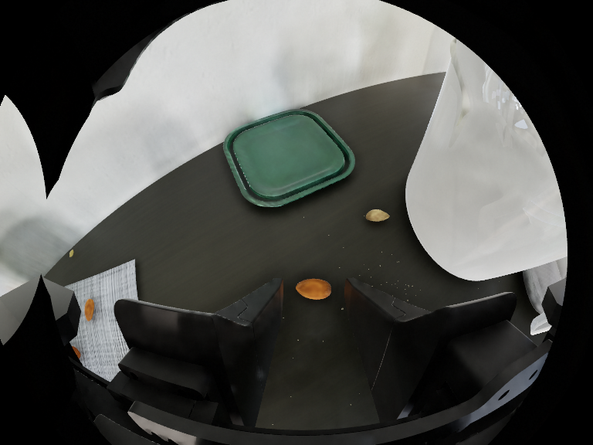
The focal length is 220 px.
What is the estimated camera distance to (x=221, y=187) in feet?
0.512

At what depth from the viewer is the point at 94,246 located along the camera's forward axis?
0.441ft

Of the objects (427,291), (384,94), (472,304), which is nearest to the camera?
(472,304)

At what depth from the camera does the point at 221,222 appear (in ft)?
0.469

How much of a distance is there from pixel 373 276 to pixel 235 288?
83 millimetres

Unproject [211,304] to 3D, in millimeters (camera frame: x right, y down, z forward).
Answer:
(-51, 49, 118)

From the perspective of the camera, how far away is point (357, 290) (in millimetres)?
87

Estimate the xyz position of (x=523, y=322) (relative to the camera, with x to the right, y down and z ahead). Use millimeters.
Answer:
(189, 83, 97)

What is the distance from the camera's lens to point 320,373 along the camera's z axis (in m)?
0.100

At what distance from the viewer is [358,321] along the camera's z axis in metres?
0.083

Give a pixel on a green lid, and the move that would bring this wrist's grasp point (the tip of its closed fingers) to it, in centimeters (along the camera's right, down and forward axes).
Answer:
(286, 172), offset (-1.6, -7.0, 4.8)

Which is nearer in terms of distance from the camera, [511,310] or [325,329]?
[511,310]

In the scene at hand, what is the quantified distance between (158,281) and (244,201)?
82 millimetres

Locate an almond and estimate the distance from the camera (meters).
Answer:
[319, 288], 0.118 meters

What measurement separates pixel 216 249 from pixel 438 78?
0.410m

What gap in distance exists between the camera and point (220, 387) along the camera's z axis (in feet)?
0.130

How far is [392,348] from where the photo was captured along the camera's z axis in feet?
0.180

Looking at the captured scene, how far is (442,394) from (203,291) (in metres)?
0.128

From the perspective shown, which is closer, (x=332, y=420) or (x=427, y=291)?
(x=332, y=420)
